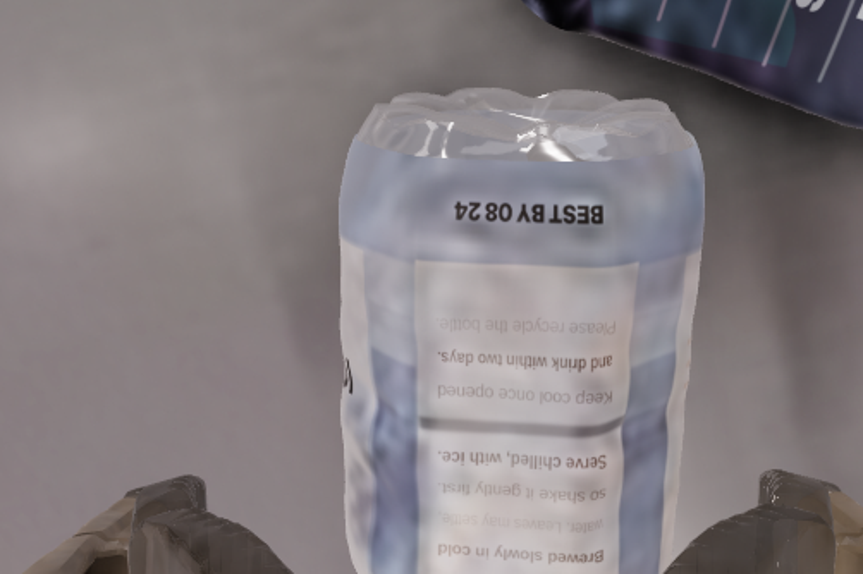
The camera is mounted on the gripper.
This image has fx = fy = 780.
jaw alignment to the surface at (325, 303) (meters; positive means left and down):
[+0.039, -0.045]
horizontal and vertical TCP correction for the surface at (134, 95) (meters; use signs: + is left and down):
[+0.085, -0.096]
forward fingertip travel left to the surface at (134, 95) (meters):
0.019
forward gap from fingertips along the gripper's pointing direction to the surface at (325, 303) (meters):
0.025
